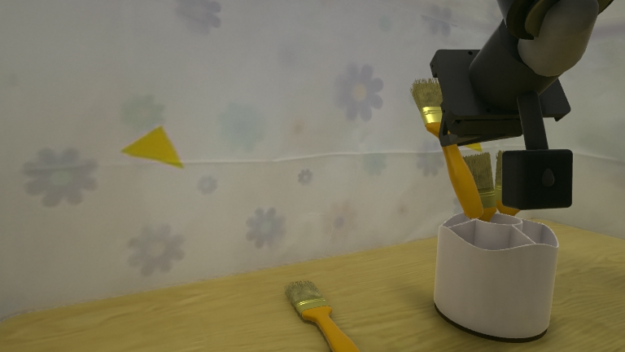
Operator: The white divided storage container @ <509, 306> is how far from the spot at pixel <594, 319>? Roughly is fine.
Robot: Around 14 cm
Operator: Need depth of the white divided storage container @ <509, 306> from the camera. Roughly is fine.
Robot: Around 37 cm
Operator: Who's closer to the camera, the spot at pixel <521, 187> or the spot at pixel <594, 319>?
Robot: The spot at pixel <521, 187>
